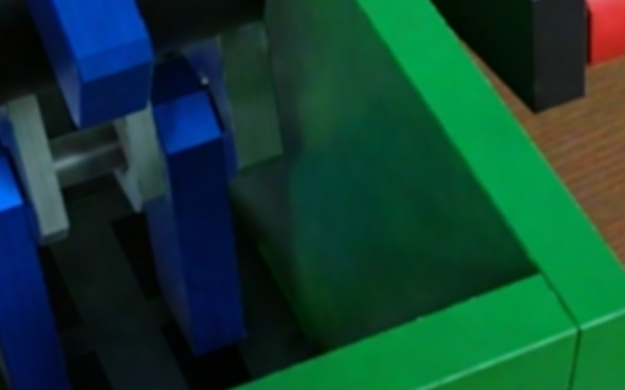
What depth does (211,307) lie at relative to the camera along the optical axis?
251 millimetres

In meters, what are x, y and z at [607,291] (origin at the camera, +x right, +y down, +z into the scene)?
(0.030, 0.010, 0.166)

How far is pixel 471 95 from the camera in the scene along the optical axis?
0.603 feet

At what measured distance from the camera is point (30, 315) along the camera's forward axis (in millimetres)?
235

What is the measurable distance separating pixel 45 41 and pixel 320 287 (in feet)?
0.258

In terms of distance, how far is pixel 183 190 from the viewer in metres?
0.231

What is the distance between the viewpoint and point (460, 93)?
18.4cm

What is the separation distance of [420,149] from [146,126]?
4.6cm

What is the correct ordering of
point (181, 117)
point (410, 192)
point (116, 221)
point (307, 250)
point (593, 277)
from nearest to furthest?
point (593, 277)
point (410, 192)
point (181, 117)
point (307, 250)
point (116, 221)

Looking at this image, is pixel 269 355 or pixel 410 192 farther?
pixel 269 355

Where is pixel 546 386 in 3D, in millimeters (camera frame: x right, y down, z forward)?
(24, 20, 168)

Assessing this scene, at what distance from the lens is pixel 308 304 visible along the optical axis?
0.267 metres

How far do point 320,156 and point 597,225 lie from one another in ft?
0.344

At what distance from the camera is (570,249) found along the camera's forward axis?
0.555 ft

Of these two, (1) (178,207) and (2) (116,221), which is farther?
(2) (116,221)

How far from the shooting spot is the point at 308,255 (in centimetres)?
25.6

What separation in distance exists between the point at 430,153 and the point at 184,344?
9.4cm
